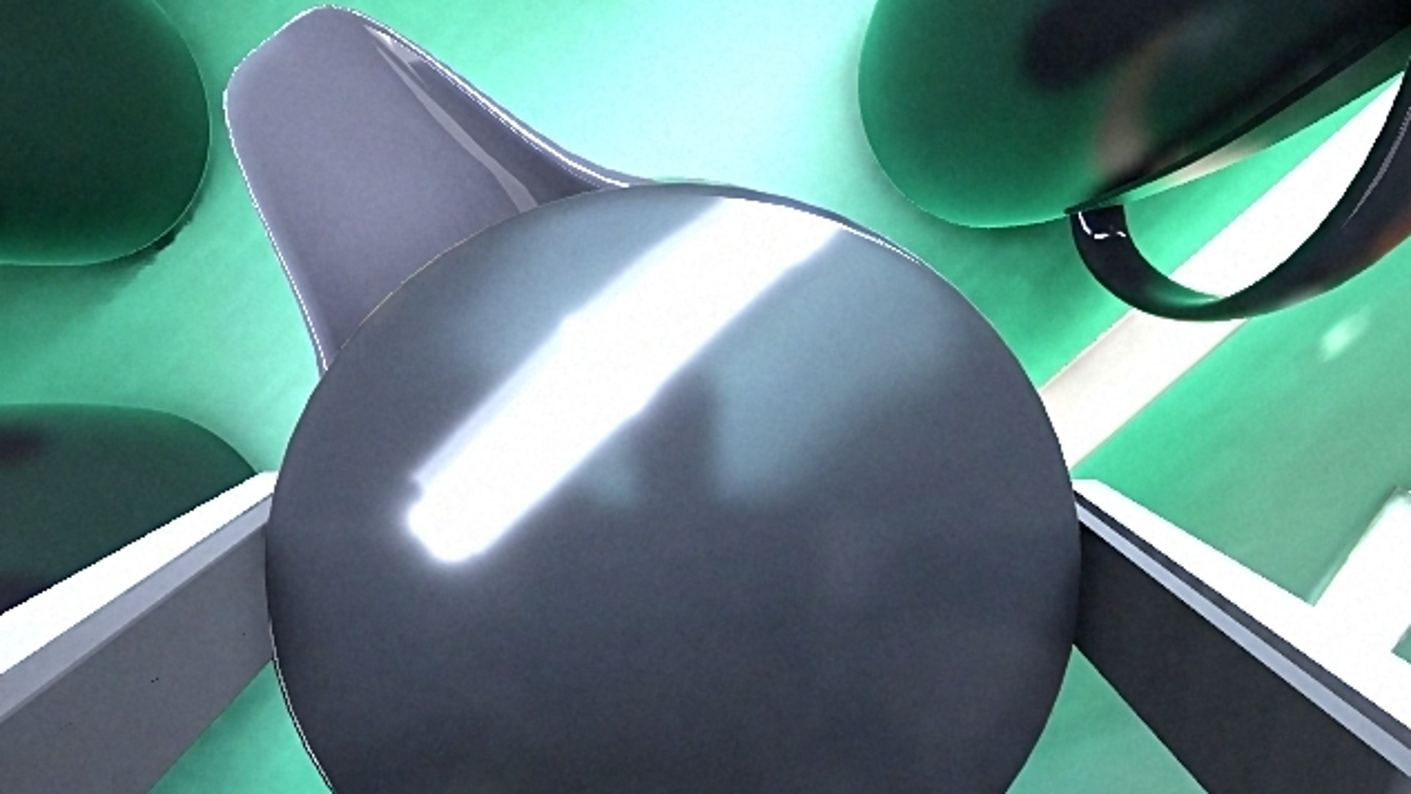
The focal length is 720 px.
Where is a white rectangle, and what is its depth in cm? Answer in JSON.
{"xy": [1380, 565], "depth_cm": 35.0}
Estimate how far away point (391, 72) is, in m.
0.074
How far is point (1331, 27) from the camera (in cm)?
13.3
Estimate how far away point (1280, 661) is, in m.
0.049
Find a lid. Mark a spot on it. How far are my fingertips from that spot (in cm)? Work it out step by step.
Where the fingertips would meet: at (685, 538), depth ≈ 8.0 cm
Lid: at (527, 621), depth ≈ 6.4 cm
Ahead = object depth − fingertip depth = 6.4 − 8.0 = -1.6 cm
Right of the fingertips ≈ -1.4 cm
Down from the fingertips ≈ 0.6 cm
Straight-line distance = √(ahead² + right² + down²) = √((-1.6)² + (-1.4)² + 0.6²) = 2.2 cm
